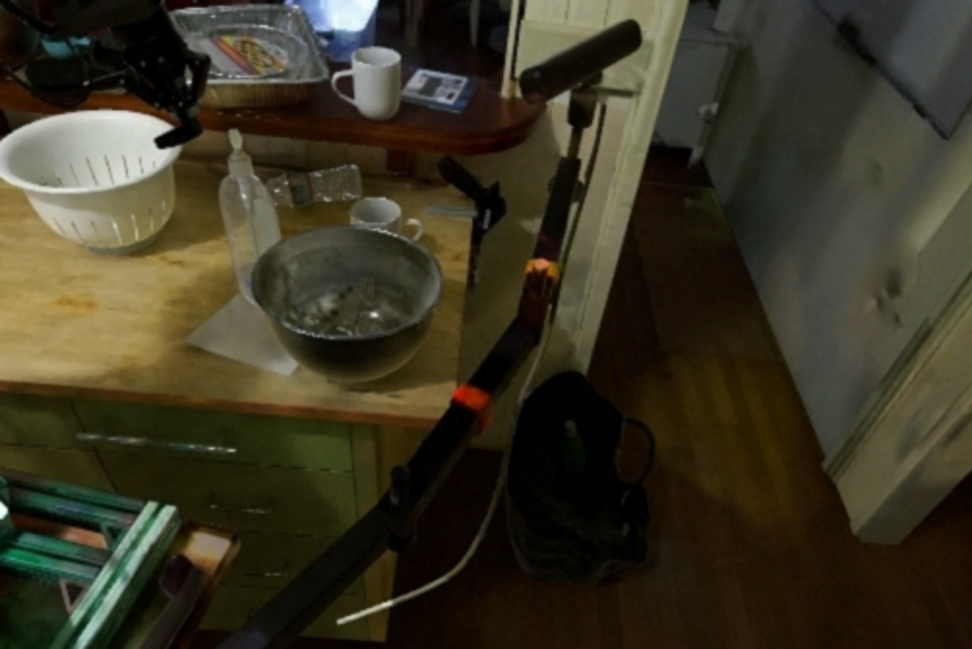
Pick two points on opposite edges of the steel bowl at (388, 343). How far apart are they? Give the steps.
Actual size ≈ 25.2 cm
Opposite edges: (253, 265), (429, 330)
Apparent size = √((429 - 253)² + (330 - 265)²) = 188 px
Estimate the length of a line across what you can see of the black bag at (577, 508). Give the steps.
Actual size ≈ 54.1 cm
Opposite edges: (575, 584), (582, 374)
Apparent size = √((582 - 575)² + (584 - 374)²) = 210 px
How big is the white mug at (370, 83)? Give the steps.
Actual size ≈ 11.7 cm
Opposite edges: (331, 83), (400, 83)
Apparent size = 400 - 331 = 69 px
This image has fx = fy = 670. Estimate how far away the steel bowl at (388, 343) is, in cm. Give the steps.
Depth = focal length × actual size / apparent size = 670 × 25.2 / 188 = 89.8 cm
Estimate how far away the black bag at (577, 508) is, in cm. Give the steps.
Depth = focal length × actual size / apparent size = 670 × 54.1 / 210 = 172.6 cm
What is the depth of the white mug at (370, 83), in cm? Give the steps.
Depth = focal length × actual size / apparent size = 670 × 11.7 / 69 = 113.6 cm
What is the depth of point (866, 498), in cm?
195.2
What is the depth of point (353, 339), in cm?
83.0
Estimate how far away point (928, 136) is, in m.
1.82
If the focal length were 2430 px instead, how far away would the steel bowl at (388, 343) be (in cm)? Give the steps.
Depth = focal length × actual size / apparent size = 2430 × 25.2 / 188 = 325.7 cm
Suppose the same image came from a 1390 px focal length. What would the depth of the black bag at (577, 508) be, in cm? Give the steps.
Depth = focal length × actual size / apparent size = 1390 × 54.1 / 210 = 358.1 cm
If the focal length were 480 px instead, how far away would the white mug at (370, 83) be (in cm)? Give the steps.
Depth = focal length × actual size / apparent size = 480 × 11.7 / 69 = 81.4 cm
